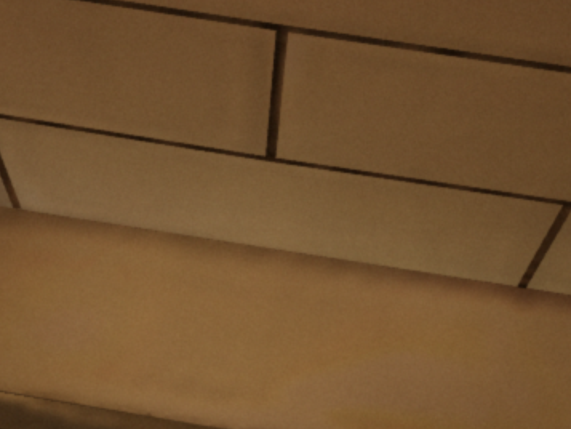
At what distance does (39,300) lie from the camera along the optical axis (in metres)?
0.231

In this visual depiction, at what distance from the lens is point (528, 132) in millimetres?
188

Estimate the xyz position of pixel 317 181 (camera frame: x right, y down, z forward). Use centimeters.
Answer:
(0.5, -0.5, 21.2)

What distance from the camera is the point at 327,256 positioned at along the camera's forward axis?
9.34 inches

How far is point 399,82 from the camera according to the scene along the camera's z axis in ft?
0.596

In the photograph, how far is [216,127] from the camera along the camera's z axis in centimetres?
20.0

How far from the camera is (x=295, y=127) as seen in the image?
197mm

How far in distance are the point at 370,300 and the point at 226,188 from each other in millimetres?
36

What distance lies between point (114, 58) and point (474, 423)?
0.091 metres

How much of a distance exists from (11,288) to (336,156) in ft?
0.226

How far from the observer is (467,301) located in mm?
234

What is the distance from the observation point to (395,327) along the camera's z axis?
23.2cm

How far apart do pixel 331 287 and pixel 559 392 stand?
0.045 m

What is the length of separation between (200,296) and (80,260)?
0.024 meters

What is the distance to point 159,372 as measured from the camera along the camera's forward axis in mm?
226

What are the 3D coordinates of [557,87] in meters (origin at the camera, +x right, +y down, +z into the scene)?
(0.037, -0.017, 0.177)

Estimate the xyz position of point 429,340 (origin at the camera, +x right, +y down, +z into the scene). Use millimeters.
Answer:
(26, 23, 231)

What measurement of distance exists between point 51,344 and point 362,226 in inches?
2.35
